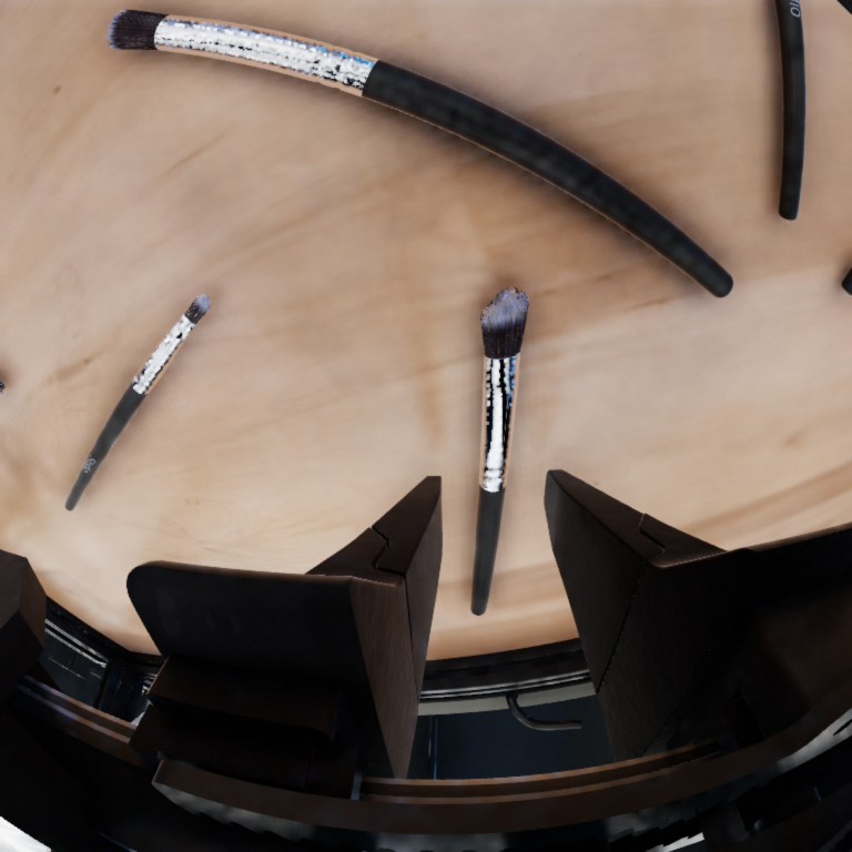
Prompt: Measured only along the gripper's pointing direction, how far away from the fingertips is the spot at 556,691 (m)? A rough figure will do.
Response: Roughly 0.04 meters.

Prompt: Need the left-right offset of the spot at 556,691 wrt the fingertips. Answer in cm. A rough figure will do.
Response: Right by 6 centimeters.

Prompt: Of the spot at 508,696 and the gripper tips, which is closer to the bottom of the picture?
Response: The spot at 508,696.

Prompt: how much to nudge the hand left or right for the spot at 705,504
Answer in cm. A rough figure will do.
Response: Right by 8 centimeters.

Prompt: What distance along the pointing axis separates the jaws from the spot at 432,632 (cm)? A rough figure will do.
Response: Roughly 5 centimeters.

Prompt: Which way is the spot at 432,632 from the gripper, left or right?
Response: Left.

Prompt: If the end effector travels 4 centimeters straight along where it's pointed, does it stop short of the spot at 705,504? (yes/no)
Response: No.

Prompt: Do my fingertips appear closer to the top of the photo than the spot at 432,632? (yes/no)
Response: Yes.

